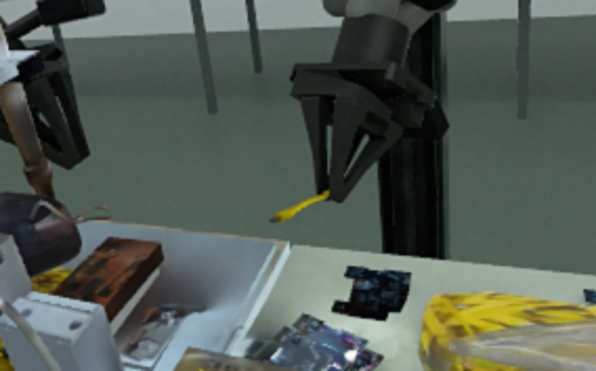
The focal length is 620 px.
- The surface at column 471, row 315 from the circuit board at column 317, row 328, distance? Tell me briefly.
- About 128 millimetres apart.
- The surface at column 26, row 22 from the surface at column 290, row 212, distance? Tell me briefly.
- About 267 millimetres apart.
- The surface at column 431, row 185 from the surface at column 3, row 66, distance? Tell me briefly.
- About 753 millimetres apart.
- The surface at column 332, row 355 from the surface at column 370, row 277, distance? Tell me briefly.
- About 111 millimetres apart.
- What's the distance from my viewpoint to the circuit board at column 317, row 328? Tell me briefly.
- 431 millimetres or so.
- I'm trying to tell which is farther from the camera, the surface at column 471, row 315 or the surface at column 431, row 185. Tell me briefly.
- The surface at column 431, row 185 is more distant.
- How far does the surface at column 370, row 277 lie from the point of view of this shot? Tell me briefly.
- I'd say 505 millimetres.
- the surface at column 26, row 22 vs the surface at column 332, row 355, which is further away
Tell me briefly.
- The surface at column 26, row 22 is more distant.
